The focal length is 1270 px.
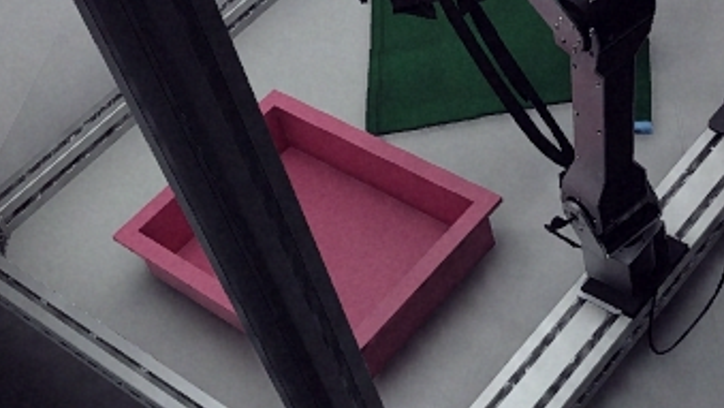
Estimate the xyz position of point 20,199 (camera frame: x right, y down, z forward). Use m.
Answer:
(-0.432, -0.005, 1.629)

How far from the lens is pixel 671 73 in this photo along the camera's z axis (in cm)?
154.5

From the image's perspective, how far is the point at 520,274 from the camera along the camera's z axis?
139.5 cm

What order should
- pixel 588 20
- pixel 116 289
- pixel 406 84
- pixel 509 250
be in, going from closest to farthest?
pixel 588 20 < pixel 509 250 < pixel 116 289 < pixel 406 84

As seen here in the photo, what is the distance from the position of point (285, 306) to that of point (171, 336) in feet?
2.139

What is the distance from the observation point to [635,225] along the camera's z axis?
4.094 ft

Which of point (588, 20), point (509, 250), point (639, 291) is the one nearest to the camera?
point (588, 20)

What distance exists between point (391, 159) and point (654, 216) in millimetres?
330

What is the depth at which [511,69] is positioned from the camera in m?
1.250

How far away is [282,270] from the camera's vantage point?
0.814 meters

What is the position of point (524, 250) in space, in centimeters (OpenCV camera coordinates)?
(18.2, 5.3, 141.6)

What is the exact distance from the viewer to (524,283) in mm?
1386

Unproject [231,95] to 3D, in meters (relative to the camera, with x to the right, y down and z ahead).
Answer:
(-0.073, -0.061, 0.717)

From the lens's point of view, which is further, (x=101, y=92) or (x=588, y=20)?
(x=101, y=92)

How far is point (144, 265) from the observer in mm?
1544

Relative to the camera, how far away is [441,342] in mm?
1360

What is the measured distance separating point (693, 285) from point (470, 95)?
16.13 inches

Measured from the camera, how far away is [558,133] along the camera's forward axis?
1.263 m

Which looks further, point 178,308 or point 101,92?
point 101,92

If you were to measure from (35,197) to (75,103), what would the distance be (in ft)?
0.443

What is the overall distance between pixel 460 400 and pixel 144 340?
387 millimetres

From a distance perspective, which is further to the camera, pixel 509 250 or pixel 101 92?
pixel 101 92

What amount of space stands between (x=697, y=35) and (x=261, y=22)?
24.07 inches
